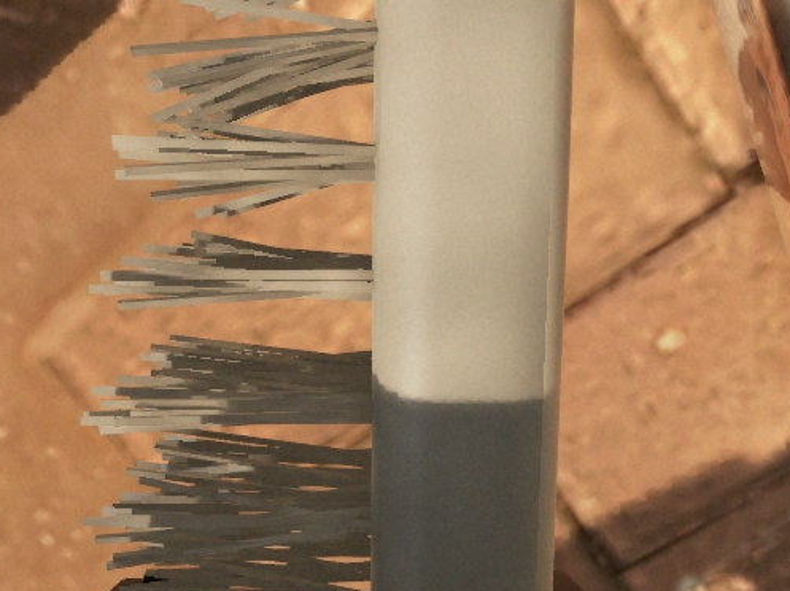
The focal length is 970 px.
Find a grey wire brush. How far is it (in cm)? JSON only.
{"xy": [433, 315], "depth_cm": 6.6}
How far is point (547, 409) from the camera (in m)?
0.068
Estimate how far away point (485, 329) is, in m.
0.066
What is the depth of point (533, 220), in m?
0.065
